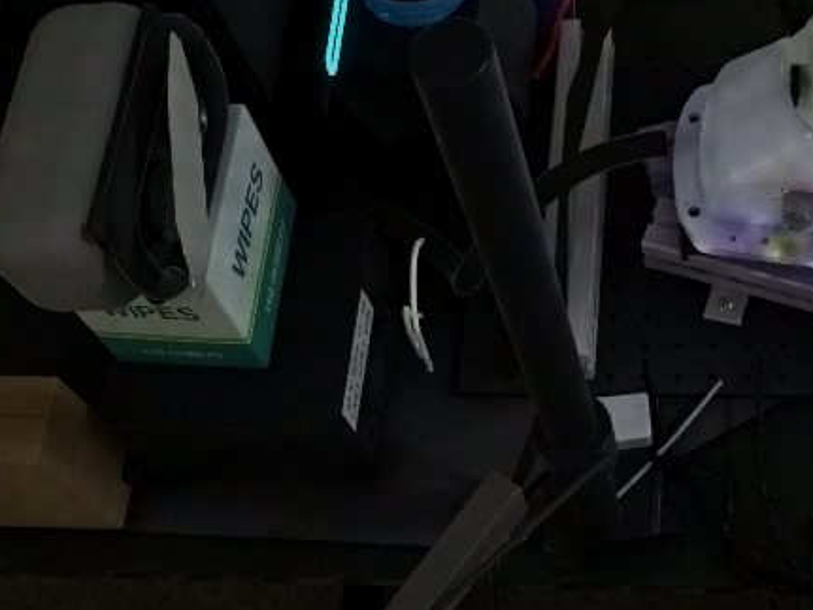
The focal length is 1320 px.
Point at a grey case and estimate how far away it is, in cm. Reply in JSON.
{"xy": [63, 161], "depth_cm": 73.4}
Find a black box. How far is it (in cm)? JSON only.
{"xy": [308, 406], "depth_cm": 88.7}
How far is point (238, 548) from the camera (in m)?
0.965
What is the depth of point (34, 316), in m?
1.040
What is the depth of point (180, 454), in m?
0.946
